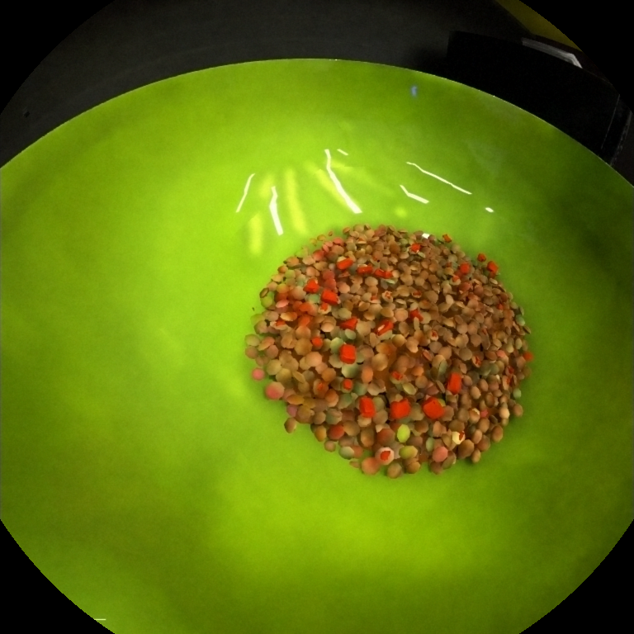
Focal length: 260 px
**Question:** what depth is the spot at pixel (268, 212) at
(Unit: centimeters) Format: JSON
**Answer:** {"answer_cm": 10.3}

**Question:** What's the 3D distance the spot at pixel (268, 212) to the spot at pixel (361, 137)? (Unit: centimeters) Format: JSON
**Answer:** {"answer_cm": 6.3}

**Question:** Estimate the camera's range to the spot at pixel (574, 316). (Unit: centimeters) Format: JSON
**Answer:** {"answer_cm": 7.1}

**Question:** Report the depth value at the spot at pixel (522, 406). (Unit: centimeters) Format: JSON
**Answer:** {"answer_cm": 6.7}

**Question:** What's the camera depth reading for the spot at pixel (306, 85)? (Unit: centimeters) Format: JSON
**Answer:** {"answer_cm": 8.3}

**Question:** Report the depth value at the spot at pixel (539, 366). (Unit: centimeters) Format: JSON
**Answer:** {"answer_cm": 7.4}

